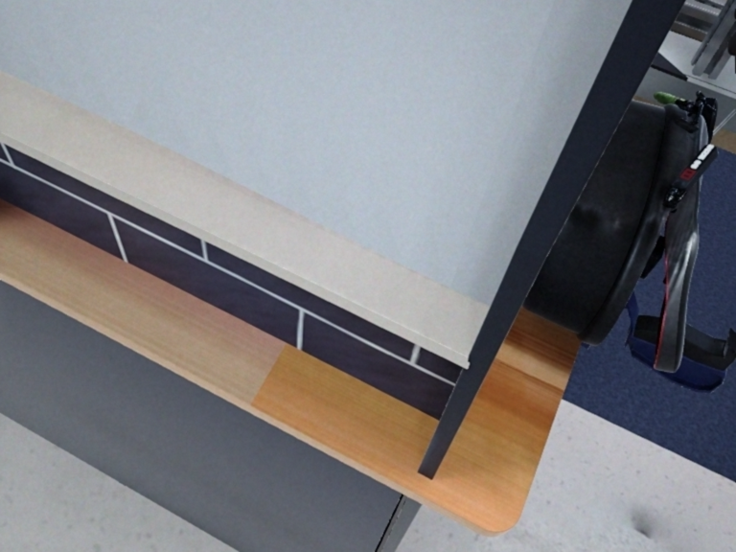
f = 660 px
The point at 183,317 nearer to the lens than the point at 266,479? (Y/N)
Y.
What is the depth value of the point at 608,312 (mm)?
Depth: 345 millimeters.
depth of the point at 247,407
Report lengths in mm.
Depth: 371 millimeters.
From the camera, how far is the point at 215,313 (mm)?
The camera is 398 millimeters from the point at 215,313.
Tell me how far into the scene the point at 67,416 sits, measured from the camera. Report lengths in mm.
The point at 67,416 sits about 682 millimeters away.
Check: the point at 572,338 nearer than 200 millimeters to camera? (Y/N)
N.
